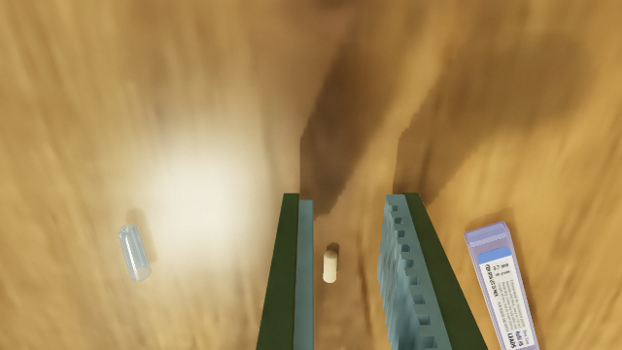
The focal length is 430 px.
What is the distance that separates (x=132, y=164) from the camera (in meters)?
0.103

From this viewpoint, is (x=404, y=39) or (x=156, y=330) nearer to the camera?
(x=404, y=39)

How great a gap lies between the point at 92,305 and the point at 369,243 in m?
0.085

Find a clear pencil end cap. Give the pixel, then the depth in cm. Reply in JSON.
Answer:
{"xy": [131, 253], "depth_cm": 11.0}

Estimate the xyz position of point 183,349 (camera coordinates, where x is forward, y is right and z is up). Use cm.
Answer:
(14.2, -4.2, -5.7)

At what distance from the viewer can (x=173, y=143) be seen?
0.327 ft

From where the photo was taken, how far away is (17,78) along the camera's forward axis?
0.091m

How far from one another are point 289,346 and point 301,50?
0.056 meters

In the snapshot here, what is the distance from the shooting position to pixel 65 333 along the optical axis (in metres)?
0.137

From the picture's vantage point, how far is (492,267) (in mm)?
114

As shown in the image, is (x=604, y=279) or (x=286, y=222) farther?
(x=604, y=279)

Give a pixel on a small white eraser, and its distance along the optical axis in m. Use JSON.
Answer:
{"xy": [332, 257], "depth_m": 0.115}

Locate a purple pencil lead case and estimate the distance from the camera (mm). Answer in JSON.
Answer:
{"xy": [506, 323], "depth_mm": 126}

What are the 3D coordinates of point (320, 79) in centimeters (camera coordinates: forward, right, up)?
(9.1, 0.2, 2.0)

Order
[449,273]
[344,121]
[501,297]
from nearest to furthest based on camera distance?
1. [449,273]
2. [344,121]
3. [501,297]

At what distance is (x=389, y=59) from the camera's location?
89 millimetres

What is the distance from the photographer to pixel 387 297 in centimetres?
9.5

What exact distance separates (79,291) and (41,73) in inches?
2.64

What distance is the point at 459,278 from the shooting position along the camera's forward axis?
0.407 ft

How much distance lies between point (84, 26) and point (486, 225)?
10.4 centimetres
